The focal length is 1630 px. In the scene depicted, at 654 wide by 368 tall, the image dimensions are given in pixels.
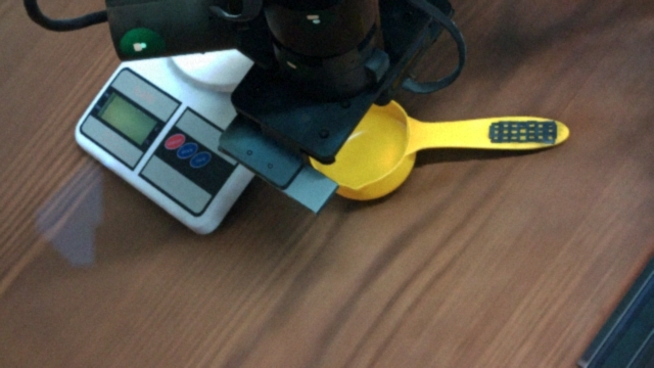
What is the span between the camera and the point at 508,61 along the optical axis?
1.004m

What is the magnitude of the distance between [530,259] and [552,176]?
0.055 metres

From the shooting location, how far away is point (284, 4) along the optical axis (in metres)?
0.759

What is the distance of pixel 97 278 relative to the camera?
1.060 meters

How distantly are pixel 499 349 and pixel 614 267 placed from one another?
7.8cm

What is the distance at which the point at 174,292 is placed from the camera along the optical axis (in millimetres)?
1025

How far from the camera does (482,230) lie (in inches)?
37.29

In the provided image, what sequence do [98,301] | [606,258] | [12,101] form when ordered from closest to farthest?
[606,258] → [98,301] → [12,101]

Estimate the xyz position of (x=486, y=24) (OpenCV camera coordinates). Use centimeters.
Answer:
(10.1, -10.1, 102.8)

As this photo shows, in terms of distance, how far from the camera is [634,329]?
33.50 inches

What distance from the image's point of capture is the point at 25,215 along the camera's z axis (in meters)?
1.120

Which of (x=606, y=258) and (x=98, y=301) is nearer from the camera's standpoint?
(x=606, y=258)

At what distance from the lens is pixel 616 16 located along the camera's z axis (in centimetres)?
98.6

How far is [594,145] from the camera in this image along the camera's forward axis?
0.944m

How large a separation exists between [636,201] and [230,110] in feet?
0.922

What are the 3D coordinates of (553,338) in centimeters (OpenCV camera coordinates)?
(12.4, 8.5, 89.0)

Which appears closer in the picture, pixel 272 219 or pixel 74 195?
pixel 272 219

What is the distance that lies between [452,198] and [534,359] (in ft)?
0.409

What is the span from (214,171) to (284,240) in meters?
0.069

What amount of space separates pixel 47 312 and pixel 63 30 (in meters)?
0.346

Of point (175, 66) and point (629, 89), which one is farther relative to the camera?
point (175, 66)

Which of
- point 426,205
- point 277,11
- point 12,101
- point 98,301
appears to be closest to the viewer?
point 277,11

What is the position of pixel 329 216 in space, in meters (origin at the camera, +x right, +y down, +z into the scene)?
(0.002, 0.020, 1.002)
